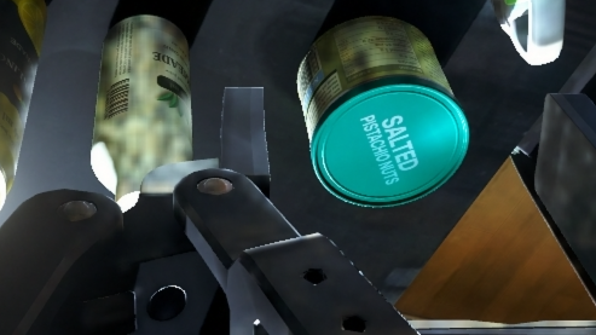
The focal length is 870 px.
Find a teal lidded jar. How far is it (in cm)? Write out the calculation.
Location: (347, 52)
Endpoints: (298, 91), (432, 46)
Apparent size = sqrt((432 - 298)^2 + (91 - 46)^2) = 141 px
Actual size: about 8.1 cm
Distance from the camera = focal length * actual size / apparent size = 870 * 8.1 / 141 = 50.0 cm
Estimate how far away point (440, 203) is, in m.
0.593
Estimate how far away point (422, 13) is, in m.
0.506
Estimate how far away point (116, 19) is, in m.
0.480
